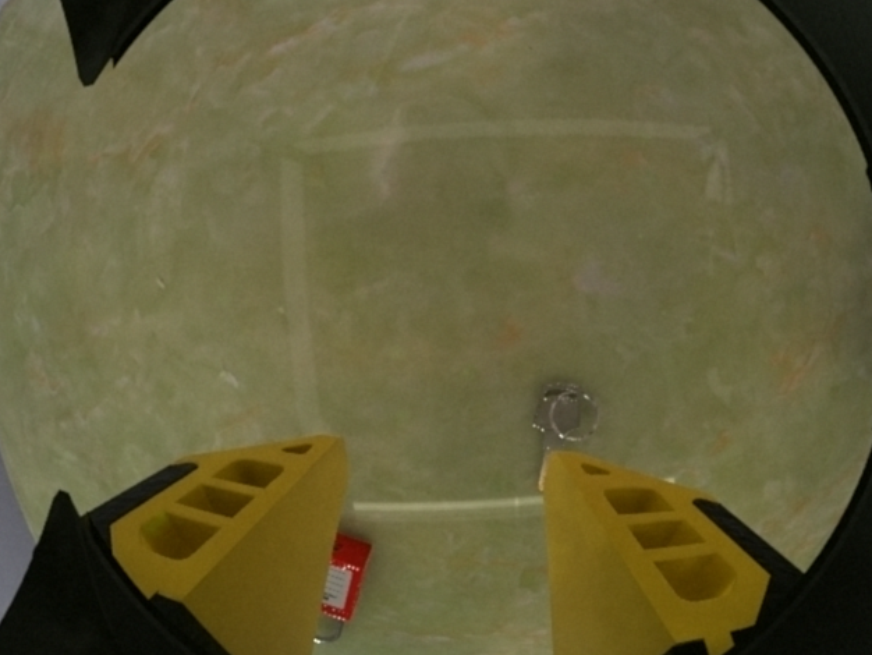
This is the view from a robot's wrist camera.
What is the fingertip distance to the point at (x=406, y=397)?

8.8 centimetres

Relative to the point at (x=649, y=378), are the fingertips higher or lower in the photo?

Lower

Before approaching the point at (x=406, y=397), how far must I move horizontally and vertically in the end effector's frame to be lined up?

2.3 centimetres to the left, 3.7 centimetres down

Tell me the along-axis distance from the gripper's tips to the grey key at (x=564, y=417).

7.1 centimetres

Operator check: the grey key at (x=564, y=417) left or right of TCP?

Right

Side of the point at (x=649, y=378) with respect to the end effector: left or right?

Right

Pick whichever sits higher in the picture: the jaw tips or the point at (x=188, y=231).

The point at (x=188, y=231)

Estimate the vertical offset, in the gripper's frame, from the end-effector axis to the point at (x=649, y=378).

2.8 centimetres down

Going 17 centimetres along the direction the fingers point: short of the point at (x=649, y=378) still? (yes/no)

No

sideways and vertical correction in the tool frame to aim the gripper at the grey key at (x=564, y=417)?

4.5 centimetres to the right, 4.3 centimetres down

